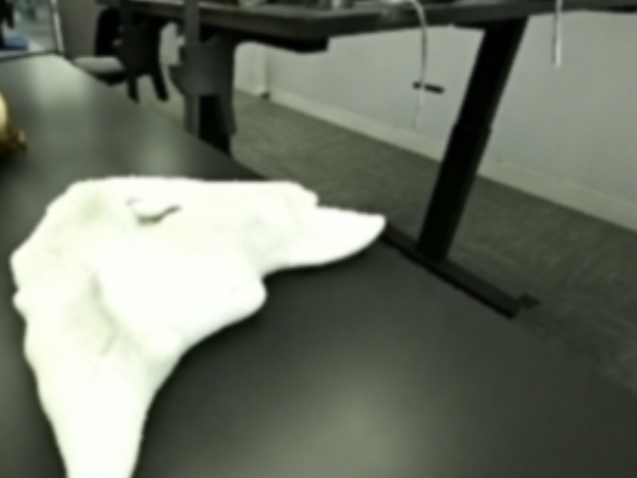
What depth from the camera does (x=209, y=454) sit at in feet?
0.594

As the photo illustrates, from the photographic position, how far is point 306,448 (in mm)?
196

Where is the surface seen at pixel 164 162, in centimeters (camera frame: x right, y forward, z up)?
(-17.3, 41.9, 8.3)

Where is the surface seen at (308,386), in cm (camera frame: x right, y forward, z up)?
(-1.3, 22.3, -7.2)

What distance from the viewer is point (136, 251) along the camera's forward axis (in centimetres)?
23.3

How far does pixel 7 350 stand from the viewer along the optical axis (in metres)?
0.194

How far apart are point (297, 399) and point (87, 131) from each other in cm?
43.4

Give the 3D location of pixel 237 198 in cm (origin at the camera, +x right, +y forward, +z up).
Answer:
(-6.6, 29.8, 3.1)

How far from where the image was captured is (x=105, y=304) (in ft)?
0.640

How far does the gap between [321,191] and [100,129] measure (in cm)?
158.0

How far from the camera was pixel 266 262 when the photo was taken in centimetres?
27.2

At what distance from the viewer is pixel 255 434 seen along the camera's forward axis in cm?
19.4

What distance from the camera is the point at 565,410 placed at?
24.7cm

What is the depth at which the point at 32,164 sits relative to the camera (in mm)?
372

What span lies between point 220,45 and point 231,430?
47.6 cm

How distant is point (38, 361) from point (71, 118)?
1.491 feet
